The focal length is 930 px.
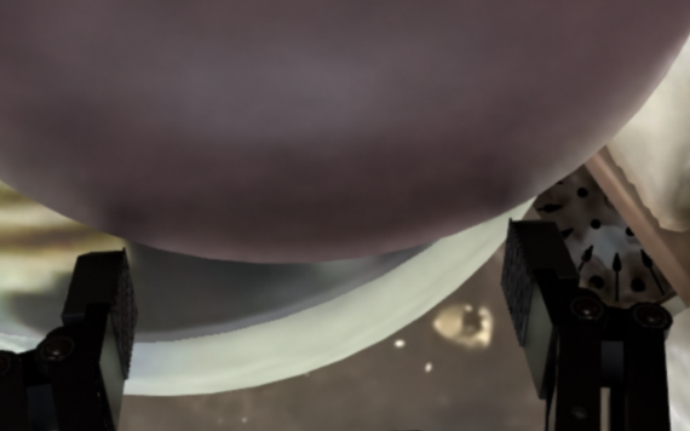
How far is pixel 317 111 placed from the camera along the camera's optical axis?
132mm

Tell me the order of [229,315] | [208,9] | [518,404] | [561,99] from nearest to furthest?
[208,9], [561,99], [229,315], [518,404]

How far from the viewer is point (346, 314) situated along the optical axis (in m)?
0.243

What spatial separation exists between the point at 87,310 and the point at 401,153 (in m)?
0.061

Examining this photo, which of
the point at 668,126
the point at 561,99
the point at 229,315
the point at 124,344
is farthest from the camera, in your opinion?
the point at 668,126

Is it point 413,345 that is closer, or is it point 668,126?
point 668,126

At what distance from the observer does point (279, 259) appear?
0.556ft

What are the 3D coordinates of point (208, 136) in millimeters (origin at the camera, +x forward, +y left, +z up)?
(136, 20, 12)

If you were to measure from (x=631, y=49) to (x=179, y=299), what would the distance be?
119 millimetres

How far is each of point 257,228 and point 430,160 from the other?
32 millimetres

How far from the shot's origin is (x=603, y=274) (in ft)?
1.873

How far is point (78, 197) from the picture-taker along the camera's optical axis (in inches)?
6.28

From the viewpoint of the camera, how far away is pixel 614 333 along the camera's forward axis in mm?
156

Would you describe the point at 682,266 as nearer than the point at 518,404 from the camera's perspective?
Yes

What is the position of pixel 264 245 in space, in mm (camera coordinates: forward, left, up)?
(163, 14, -5)

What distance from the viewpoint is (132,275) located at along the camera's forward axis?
218mm

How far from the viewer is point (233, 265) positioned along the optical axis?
0.219m

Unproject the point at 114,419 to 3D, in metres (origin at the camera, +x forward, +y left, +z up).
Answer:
(0.159, 0.039, -0.035)

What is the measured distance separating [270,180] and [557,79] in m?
0.046

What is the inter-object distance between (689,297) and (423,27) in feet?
1.118

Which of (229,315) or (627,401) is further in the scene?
(229,315)

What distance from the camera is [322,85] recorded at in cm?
13.0

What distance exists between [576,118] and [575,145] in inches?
0.53
